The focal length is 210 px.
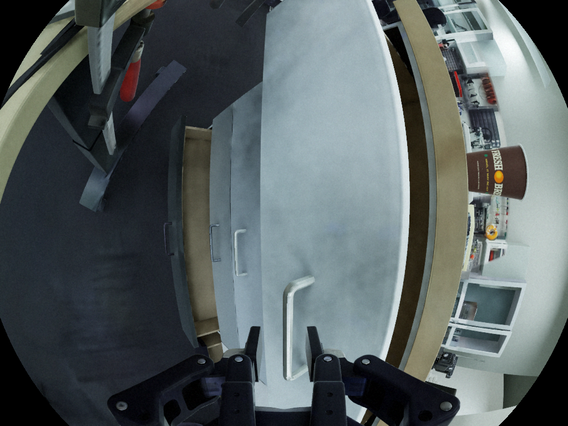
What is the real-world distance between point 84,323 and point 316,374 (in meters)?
0.976

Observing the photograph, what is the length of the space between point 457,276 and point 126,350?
110.0cm

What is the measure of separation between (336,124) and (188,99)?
0.887 metres

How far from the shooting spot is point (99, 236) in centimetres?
55.5

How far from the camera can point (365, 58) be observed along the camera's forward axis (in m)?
0.113

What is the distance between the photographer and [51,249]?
40.8cm

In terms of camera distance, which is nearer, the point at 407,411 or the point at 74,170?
the point at 407,411

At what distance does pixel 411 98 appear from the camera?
1.162 ft

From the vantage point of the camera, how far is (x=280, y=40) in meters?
0.179

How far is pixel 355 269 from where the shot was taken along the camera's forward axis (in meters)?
0.132

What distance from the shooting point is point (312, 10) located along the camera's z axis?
0.463 ft

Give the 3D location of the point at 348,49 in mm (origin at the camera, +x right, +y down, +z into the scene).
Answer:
(50, -127, 122)

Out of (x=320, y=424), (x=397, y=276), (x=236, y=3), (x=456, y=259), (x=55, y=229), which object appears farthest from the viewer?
(x=236, y=3)

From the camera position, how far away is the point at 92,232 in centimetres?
53.5

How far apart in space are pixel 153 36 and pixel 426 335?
1294 millimetres

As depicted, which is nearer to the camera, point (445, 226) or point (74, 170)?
point (445, 226)

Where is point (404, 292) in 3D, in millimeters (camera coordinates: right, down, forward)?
(281, 184, 406)
